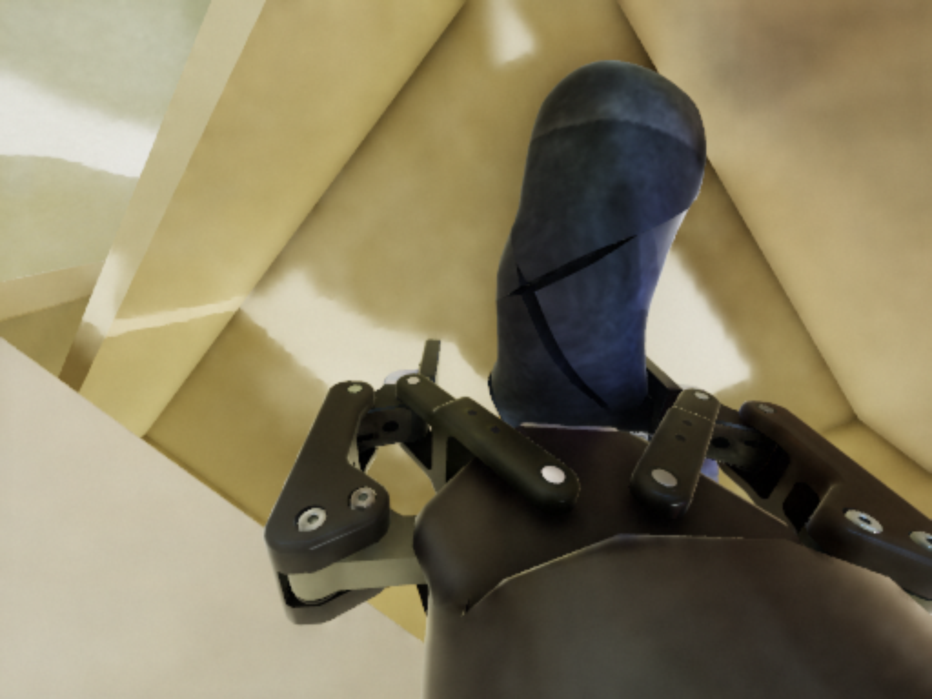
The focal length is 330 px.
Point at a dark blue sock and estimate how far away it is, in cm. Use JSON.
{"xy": [632, 173], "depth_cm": 11.1}
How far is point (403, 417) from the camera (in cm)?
11.2
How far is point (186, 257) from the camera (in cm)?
14.7
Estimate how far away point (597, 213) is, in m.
0.110
